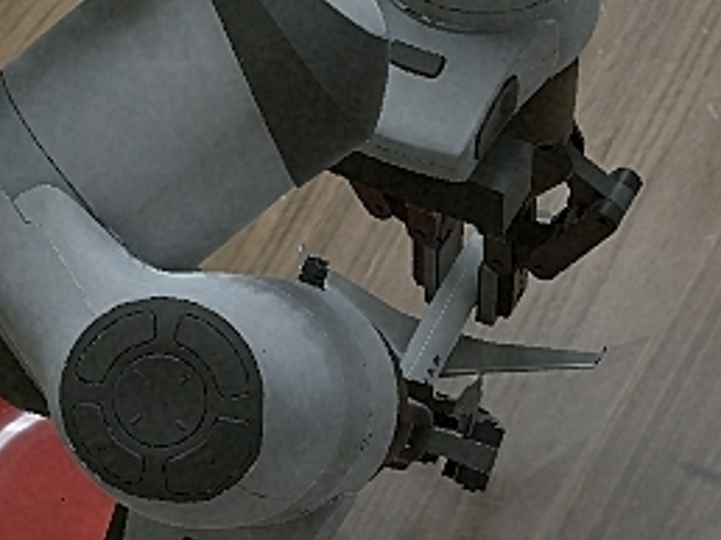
Find the distance between the spot at (278, 309) and the camera. Tell me briefly.
It's roughly 2.47m from the lens.

Say the depth of the spot at (691, 37). Tell me briefly.
Roughly 3.01m.

Determine whether the spot at (322, 253) is positioned farther from the camera than the spot at (319, 166). True or false?
True.

Guess how far the spot at (579, 15) is from the lens. Tell me briefly.
Depth: 2.64m.

